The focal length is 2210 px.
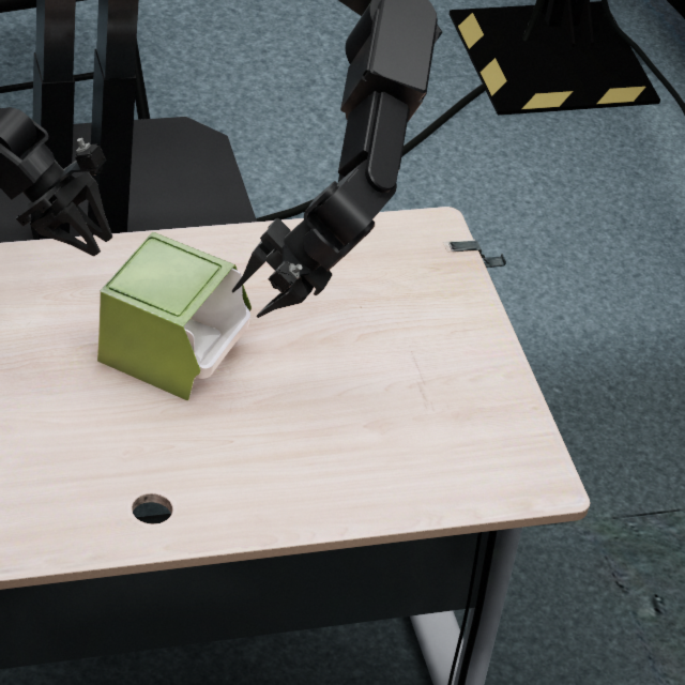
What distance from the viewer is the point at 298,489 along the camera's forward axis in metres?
2.757

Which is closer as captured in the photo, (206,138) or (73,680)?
(73,680)

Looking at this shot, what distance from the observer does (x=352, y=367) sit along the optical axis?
2.928 meters

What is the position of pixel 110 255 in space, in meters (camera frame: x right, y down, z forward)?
(-0.319, -0.120, 3.038)

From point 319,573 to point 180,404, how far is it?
322 mm

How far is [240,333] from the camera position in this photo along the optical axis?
9.421 ft

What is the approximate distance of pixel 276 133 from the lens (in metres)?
4.277

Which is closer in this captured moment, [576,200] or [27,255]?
[27,255]

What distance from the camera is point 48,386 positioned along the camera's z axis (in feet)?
9.317

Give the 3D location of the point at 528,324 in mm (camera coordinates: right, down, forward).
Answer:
(333, -32, 3953)

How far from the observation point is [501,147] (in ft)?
14.184

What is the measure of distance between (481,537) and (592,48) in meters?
1.876

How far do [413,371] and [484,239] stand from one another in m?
1.213

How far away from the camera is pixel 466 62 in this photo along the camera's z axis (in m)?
4.516

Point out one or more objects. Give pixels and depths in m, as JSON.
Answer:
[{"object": "green plastic box", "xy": [153, 299], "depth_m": 2.795}]

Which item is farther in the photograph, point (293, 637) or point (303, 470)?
point (293, 637)

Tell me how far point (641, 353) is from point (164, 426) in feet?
4.445

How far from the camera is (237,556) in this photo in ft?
8.775
